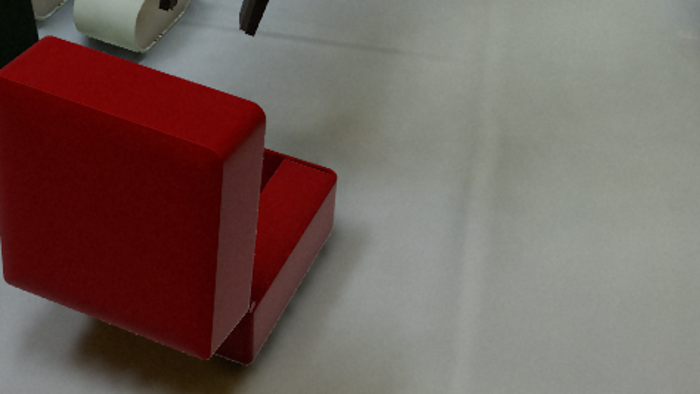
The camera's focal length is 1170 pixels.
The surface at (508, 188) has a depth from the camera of 65 cm.
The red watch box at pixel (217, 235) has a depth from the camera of 45 cm.
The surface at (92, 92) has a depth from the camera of 44 cm.
